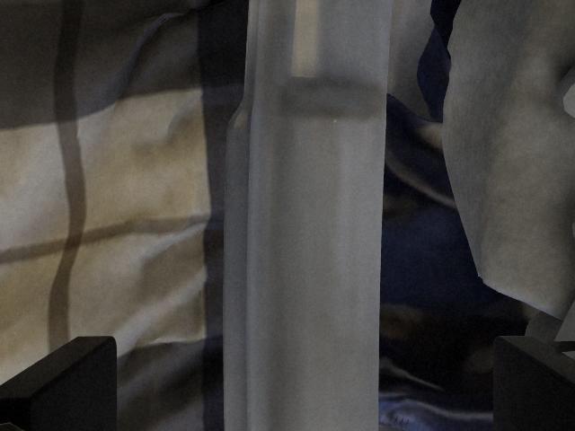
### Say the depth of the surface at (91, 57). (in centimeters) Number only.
30.4

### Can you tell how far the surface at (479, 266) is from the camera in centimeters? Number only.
16.4

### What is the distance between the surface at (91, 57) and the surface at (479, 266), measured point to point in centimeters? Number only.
23.0

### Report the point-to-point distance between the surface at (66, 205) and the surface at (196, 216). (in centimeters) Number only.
7.7

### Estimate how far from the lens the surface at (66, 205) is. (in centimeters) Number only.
33.6

